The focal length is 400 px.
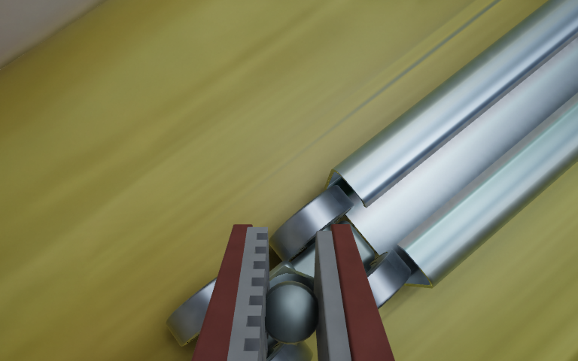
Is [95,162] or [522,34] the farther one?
[95,162]

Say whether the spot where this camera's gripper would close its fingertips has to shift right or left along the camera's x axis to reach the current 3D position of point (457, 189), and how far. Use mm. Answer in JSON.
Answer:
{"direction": "right", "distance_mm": 73}

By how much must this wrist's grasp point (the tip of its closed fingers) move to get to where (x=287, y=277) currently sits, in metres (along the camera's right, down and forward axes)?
(-0.001, 0.006, 0.010)

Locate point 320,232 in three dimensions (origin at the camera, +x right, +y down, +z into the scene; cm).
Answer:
(0.6, 1.0, 7.8)

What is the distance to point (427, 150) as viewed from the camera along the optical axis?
139mm

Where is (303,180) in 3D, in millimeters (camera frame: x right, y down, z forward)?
(7, 0, 177)

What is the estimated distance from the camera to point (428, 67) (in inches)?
7.47

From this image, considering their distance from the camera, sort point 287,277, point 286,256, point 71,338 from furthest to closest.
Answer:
1. point 71,338
2. point 286,256
3. point 287,277

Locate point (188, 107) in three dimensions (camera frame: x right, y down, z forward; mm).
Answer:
(-47, -34, 185)

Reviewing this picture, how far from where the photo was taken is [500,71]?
145 mm

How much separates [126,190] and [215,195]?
4.0cm

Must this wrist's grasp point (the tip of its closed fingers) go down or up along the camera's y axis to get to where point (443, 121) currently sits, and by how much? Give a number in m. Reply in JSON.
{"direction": "up", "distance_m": 0.038}

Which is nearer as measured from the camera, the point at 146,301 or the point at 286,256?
the point at 286,256

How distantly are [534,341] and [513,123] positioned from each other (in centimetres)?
9.3

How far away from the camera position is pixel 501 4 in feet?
0.65

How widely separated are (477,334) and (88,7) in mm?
244

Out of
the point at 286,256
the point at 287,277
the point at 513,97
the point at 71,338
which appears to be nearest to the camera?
the point at 287,277

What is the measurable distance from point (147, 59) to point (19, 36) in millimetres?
67

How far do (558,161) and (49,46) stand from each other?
8.79 inches

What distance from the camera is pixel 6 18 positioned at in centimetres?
18.6

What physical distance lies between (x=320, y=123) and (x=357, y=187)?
56 mm

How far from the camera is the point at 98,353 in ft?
0.53

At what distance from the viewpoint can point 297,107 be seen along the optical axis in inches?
7.29

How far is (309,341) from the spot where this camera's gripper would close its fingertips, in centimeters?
9.2

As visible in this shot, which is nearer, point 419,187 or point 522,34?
point 522,34

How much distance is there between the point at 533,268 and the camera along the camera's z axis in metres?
0.17

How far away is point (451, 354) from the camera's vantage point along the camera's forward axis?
0.527 feet
